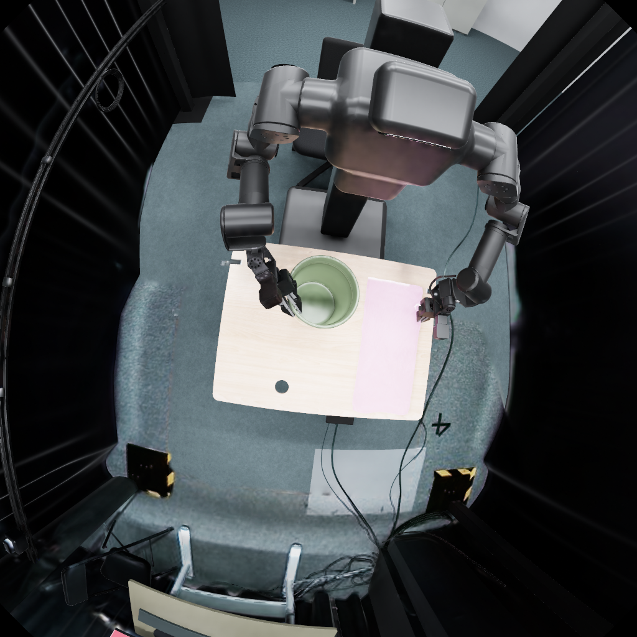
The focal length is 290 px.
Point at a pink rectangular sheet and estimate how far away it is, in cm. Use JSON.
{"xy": [394, 382], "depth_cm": 105.4}
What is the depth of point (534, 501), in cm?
116.2
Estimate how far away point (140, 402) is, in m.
1.545
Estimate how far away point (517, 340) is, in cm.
169.4
